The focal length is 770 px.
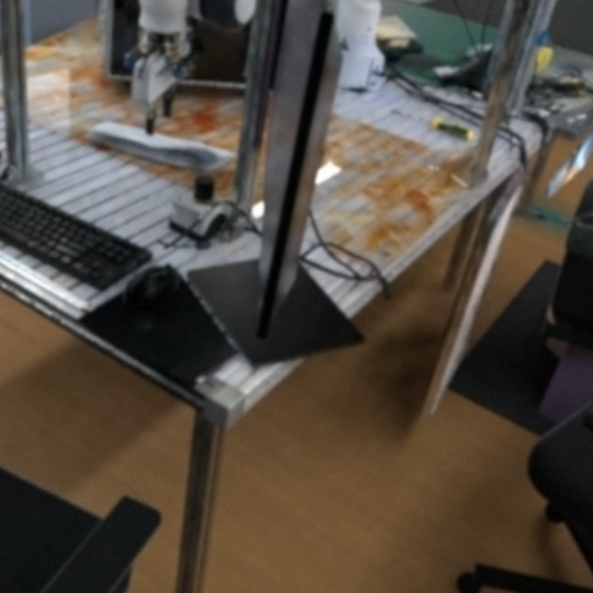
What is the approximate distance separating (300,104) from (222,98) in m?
1.24

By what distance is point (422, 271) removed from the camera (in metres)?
2.81

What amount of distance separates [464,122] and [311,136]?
1385mm

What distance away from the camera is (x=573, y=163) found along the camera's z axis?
87.68 inches

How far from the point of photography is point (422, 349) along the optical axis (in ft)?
7.96

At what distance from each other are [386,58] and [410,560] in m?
1.54

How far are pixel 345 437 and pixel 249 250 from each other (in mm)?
875

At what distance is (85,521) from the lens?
1.12 m

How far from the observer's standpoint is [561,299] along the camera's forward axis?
1.94 m

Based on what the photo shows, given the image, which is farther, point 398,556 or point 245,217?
point 398,556

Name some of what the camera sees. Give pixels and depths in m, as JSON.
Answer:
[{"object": "mouse", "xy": [154, 279], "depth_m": 1.158}, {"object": "screen", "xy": [288, 329], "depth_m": 1.157}, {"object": "black keyboard", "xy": [49, 226], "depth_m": 1.269}]

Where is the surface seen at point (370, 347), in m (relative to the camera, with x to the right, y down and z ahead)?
(0.227, 0.154, 2.396)

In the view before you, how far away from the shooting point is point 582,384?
2.14 m

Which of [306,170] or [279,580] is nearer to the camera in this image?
[306,170]

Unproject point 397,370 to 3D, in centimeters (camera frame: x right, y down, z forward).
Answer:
(30.0, 21.8, 232.4)

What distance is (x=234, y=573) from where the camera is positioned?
166.7 centimetres

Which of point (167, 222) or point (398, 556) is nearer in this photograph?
point (167, 222)

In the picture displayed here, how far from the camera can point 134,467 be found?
73.05 inches
